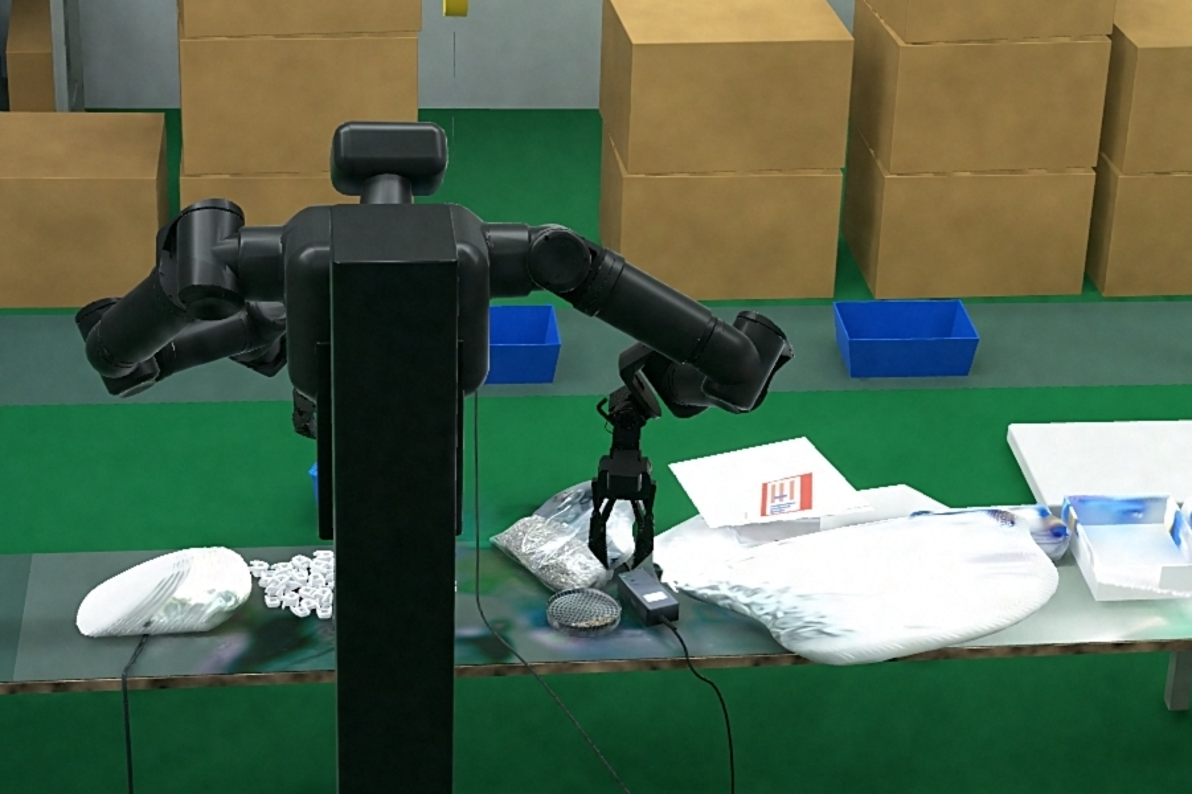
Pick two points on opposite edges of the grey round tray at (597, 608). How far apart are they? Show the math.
Real size ≈ 11.0 cm
Edge pixels: (546, 612), (620, 612)
Size in the image = 620 − 546 = 74 px
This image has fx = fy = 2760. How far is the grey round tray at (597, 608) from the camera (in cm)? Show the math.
Distance from the camera = focal length × real size ÷ size in the image = 2760 × 11.0 ÷ 74 = 410.3 cm
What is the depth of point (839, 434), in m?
4.748
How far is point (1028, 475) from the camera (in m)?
4.626
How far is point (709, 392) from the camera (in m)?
3.751
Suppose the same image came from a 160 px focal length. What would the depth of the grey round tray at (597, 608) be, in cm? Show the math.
Distance from the camera = focal length × real size ÷ size in the image = 160 × 11.0 ÷ 74 = 23.8 cm
